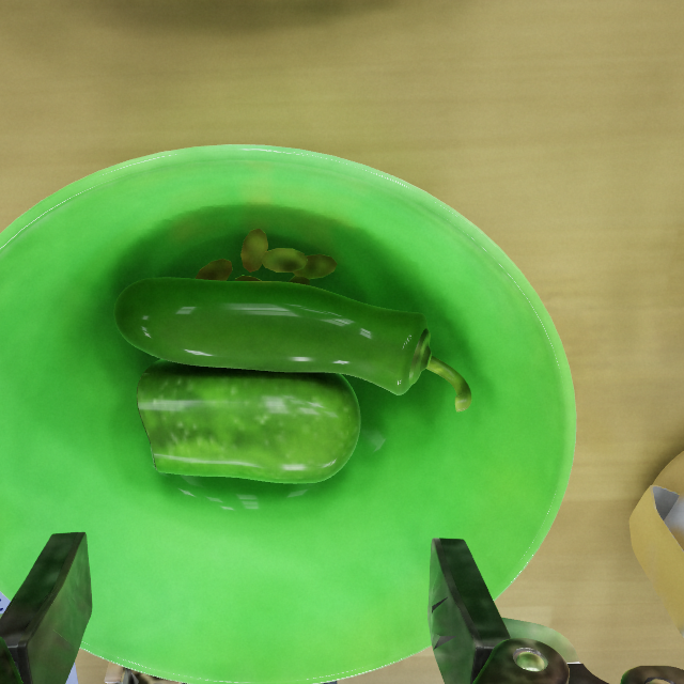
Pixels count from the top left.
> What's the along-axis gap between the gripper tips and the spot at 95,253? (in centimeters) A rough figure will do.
5
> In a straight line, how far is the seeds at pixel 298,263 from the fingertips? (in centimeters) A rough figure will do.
9
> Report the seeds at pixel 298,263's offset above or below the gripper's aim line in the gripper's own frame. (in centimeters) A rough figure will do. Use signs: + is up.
6
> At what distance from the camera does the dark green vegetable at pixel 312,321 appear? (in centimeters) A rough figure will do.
20
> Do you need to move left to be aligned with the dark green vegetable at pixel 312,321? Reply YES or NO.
NO
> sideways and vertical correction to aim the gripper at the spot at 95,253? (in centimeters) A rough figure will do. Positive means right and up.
[-5, 6]
